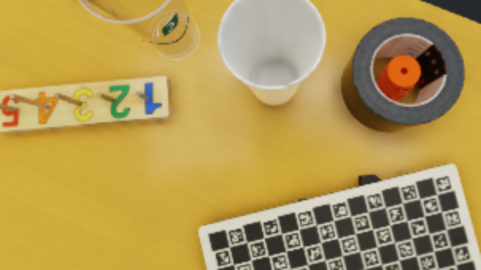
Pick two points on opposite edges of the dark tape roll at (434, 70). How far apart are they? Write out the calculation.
Real span: about 11.5 cm
Endpoints: (384, 22), (418, 125)
Span in pixels = sqrt((418 - 384)^2 + (125 - 22)^2) = 108 px
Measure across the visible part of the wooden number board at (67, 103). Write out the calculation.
Real span: about 5.3 cm
Endpoints: (66, 84), (70, 126)
Span in pixels = sqrt((70 - 66)^2 + (126 - 84)^2) = 42 px
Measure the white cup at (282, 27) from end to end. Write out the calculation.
Real span: about 9.0 cm
Endpoints: (235, 77), (308, 0)
Span in pixels = sqrt((308 - 235)^2 + (77 - 0)^2) = 106 px
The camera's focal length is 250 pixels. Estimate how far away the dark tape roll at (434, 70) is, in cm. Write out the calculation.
Distance from the camera = focal length * real span / span in pixels = 250 * 11.5 / 108 = 26.6 cm
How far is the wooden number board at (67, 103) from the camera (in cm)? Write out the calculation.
Distance from the camera = focal length * real span / span in pixels = 250 * 5.3 / 42 = 31.5 cm
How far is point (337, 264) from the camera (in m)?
0.28
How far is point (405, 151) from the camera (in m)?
0.30
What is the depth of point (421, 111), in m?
0.25
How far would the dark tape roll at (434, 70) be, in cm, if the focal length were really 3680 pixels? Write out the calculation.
Distance from the camera = focal length * real span / span in pixels = 3680 * 11.5 / 108 = 391.9 cm
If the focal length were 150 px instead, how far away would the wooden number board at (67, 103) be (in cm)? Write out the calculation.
Distance from the camera = focal length * real span / span in pixels = 150 * 5.3 / 42 = 18.9 cm
